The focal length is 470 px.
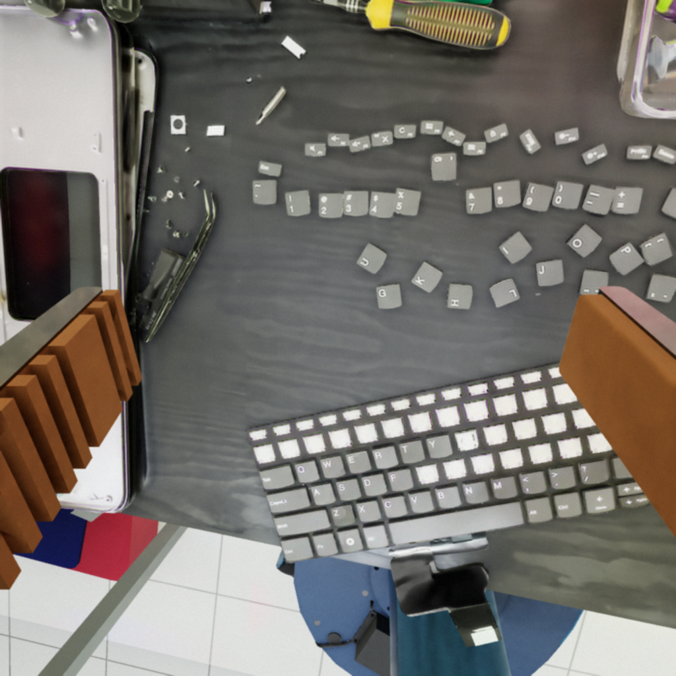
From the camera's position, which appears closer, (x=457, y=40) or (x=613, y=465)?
(x=457, y=40)

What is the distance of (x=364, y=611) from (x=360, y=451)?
728mm

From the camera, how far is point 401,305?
1.007 ft

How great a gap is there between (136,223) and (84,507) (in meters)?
0.21

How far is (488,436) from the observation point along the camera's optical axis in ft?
1.03

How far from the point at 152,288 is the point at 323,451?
16.5 centimetres

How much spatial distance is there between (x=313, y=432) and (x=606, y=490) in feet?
0.65

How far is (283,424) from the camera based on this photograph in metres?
0.33

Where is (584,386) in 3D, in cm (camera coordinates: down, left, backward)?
(0.7, -3.6, -6.9)

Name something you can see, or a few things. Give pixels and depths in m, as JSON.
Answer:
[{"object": "yellow black screwdriver", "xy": [494, 29], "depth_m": 0.256}]

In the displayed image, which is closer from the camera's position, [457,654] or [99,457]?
[99,457]

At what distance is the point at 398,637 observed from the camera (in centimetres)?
68.1

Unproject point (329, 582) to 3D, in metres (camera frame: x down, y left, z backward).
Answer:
(0.468, 0.016, -0.902)

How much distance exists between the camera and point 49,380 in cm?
5.3

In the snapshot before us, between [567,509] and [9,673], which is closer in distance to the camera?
[567,509]

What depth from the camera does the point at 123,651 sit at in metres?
1.33

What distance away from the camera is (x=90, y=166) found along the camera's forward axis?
299 millimetres

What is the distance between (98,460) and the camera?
341 mm
